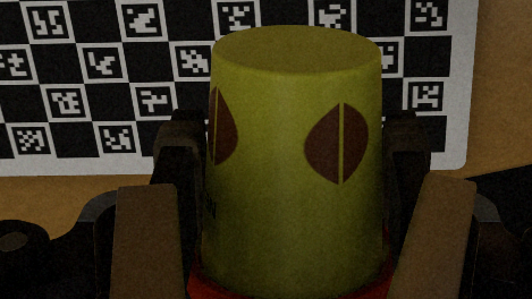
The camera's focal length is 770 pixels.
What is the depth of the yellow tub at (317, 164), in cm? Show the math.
Physical size ≈ 3.7 cm
Edges: (206, 164), (381, 164)
Apparent size = 381 - 206 = 175 px
Distance from the camera = focal length × physical size / apparent size = 770 × 3.7 / 175 = 16.3 cm
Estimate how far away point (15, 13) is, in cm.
32.3
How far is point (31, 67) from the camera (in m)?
0.335
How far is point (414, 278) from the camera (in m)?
0.111
